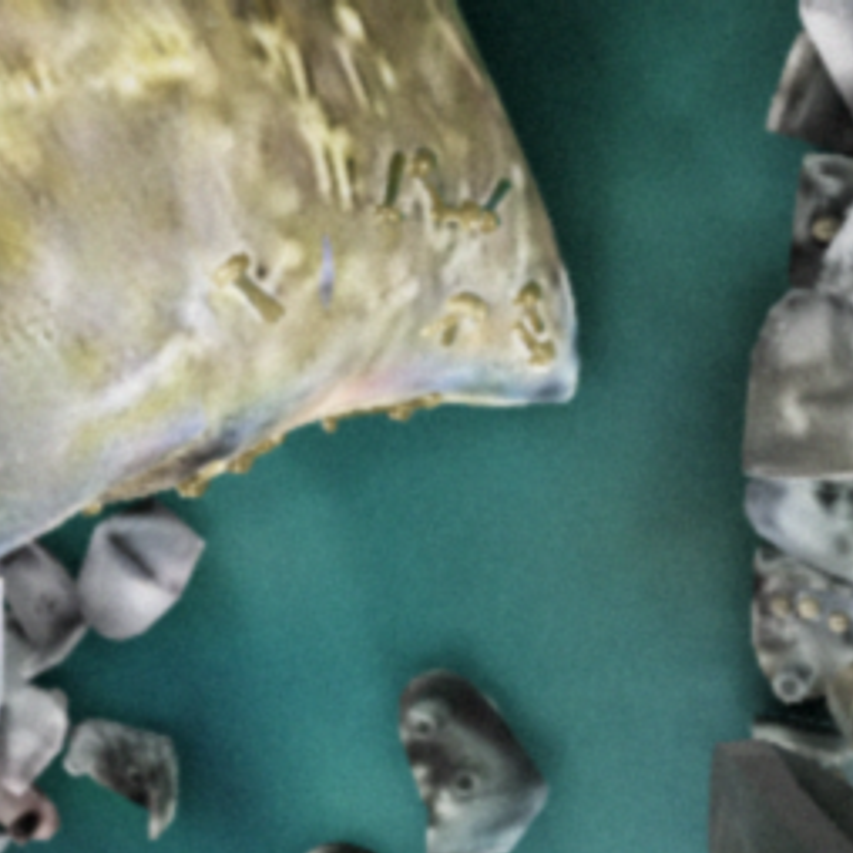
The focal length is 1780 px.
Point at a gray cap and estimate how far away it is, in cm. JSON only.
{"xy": [807, 367], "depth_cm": 22.3}
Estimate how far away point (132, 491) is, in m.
0.22
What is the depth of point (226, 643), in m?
0.32
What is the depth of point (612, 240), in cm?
24.9
